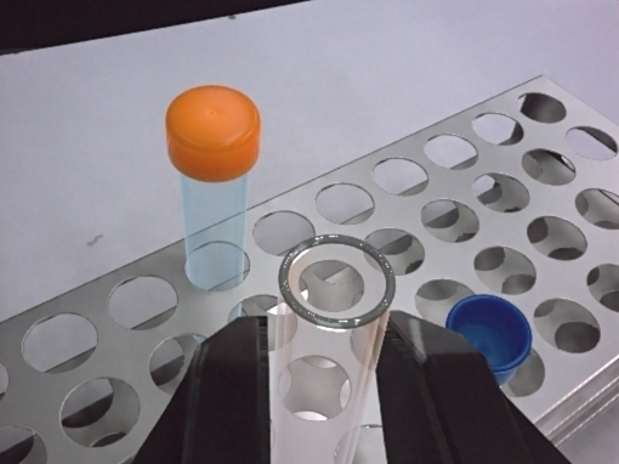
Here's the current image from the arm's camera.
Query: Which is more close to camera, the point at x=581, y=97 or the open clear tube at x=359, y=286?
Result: The open clear tube at x=359, y=286.
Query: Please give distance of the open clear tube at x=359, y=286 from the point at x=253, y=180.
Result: 23.9 centimeters.
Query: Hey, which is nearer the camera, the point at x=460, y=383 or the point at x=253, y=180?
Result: The point at x=460, y=383.
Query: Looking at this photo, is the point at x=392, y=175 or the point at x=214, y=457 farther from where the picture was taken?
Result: The point at x=392, y=175.
